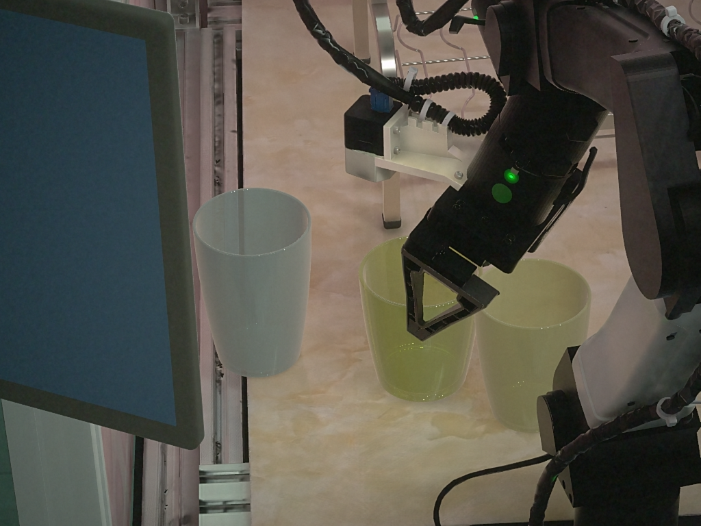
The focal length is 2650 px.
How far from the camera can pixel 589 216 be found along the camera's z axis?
77.69 inches

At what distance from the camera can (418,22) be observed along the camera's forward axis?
62.86 inches

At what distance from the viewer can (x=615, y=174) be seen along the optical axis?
2016 millimetres

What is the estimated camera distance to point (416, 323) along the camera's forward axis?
171.6 cm

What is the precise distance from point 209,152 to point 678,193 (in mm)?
787

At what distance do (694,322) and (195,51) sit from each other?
913 mm

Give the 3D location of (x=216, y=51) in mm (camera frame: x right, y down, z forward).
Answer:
(-112, -177, 2219)

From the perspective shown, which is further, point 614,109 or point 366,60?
point 366,60

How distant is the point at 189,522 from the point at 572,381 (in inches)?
12.71

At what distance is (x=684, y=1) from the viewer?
7.277 ft

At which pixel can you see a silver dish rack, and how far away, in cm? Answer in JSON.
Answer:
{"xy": [386, 29], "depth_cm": 190.7}

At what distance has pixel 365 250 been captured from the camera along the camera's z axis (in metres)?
1.945

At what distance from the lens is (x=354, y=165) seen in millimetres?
1722

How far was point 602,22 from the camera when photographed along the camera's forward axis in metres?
1.466

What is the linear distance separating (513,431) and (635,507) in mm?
187

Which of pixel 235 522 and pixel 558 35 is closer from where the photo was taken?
pixel 558 35

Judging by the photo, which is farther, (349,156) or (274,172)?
(274,172)

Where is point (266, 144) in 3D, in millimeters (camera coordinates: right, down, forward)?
(-65, -92, 2059)
